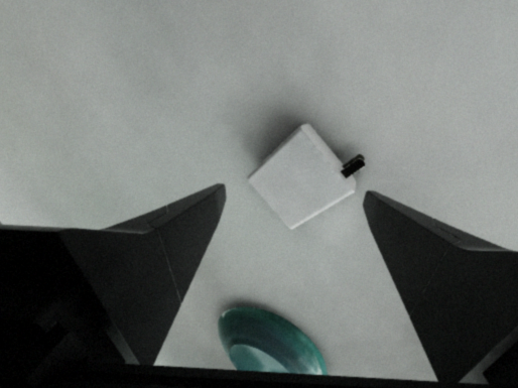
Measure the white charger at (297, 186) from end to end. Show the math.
True size ≈ 6.5 cm
Edges: (273, 209), (333, 153)
Apparent size = √((333 - 273)² + (209 - 153)²) = 82 px
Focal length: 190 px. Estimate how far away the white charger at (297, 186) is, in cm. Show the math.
Depth = focal length · true size / apparent size = 190 · 6.5 / 82 = 15.1 cm
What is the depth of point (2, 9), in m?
0.230
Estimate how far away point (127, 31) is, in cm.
17.8
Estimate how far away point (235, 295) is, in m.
0.268
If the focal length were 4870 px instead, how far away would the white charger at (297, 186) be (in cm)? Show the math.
Depth = focal length · true size / apparent size = 4870 · 6.5 / 82 = 386.0 cm
